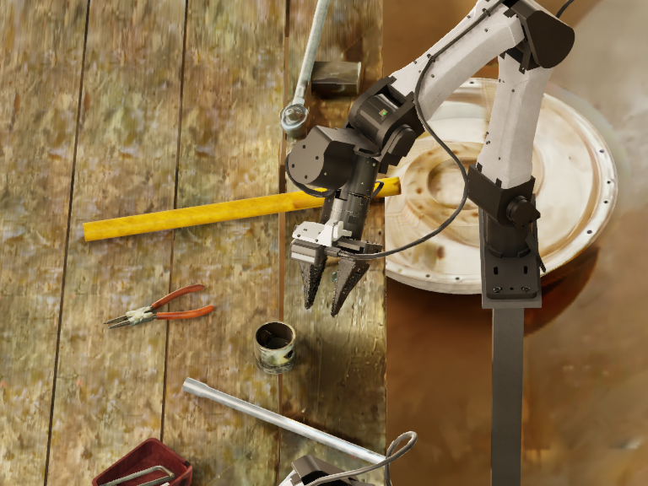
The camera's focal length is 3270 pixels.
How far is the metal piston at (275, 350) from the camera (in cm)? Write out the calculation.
Actual size ≈ 7.0 cm
Endpoints: (273, 320), (277, 373)
Size in the image = sqrt((277 - 273)^2 + (373 - 320)^2) = 53 px
Distance = focal length * actual size / size in the image = 3270 * 7.0 / 53 = 431.9 cm
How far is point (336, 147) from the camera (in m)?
4.042
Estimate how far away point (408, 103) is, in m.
4.078
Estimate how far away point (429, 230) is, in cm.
563.7
